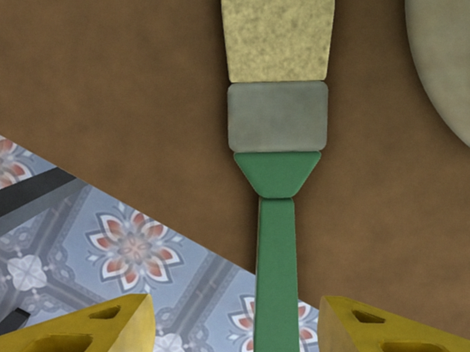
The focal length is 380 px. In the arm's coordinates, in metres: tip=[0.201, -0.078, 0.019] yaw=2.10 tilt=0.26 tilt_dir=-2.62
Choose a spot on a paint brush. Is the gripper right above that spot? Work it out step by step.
Paint brush: at (296, 36)
Going straight down, the gripper lands at: (237, 211)
Gap right in the image ~ 0.023 m
Gap up in the image ~ 0.073 m
Image right, in the arm's axes = (cos(yaw), sin(yaw)) = (cos(2.10), sin(2.10)) = (-0.505, 0.863)
Image up, in the arm's axes = (-sin(yaw), cos(yaw)) = (-0.863, -0.505)
Move = gap right * image right + gap up * image up = 0.023 * (-0.505, 0.863) + 0.073 * (-0.863, -0.505) = (-0.075, -0.017) m
New position = tip + move = (0.201, -0.078) + (-0.075, -0.017) = (0.126, -0.095) m
Distance to move = sqrt((-0.075)**2 + (-0.017)**2) = 0.077 m
Lined up (within 0.02 m)? 0.077 >= 0.02, so no
